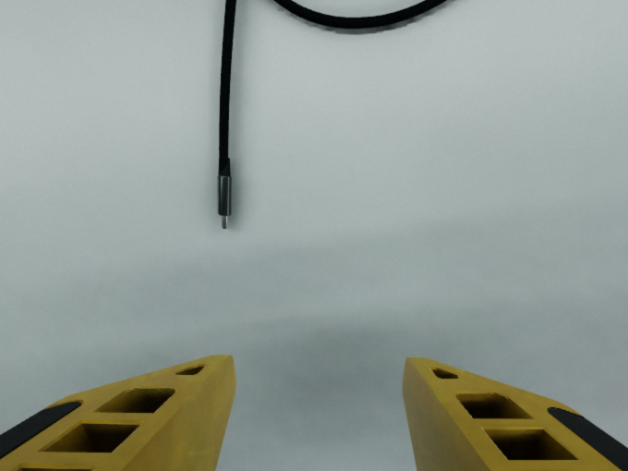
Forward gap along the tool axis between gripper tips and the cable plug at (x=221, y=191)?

0.079 m

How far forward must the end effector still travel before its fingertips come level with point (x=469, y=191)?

0.093 m

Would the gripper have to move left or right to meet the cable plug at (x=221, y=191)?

left

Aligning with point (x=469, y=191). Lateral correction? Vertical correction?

0.076 m to the right, 0.029 m up

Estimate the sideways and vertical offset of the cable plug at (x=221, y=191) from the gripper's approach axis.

0.048 m to the left, 0.032 m up

